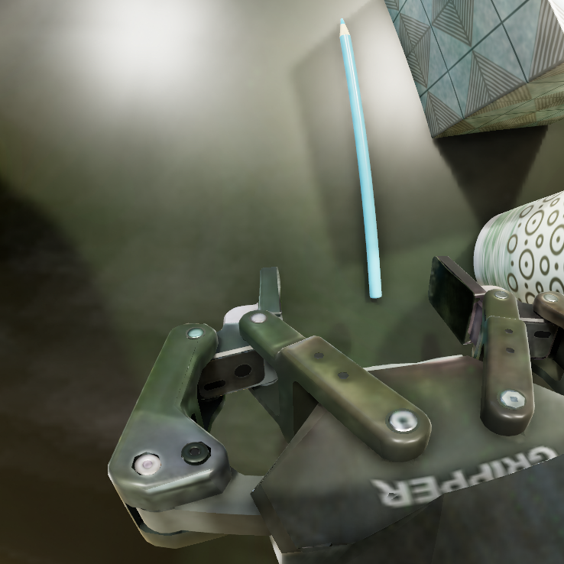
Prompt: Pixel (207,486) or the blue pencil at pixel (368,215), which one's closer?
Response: pixel (207,486)

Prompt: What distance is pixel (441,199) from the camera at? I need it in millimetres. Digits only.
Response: 225

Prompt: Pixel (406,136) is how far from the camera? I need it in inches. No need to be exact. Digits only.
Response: 9

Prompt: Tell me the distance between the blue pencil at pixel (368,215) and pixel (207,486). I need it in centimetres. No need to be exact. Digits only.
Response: 18

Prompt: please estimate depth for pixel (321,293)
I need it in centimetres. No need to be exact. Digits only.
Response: 22

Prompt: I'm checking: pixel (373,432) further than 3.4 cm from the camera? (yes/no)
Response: Yes

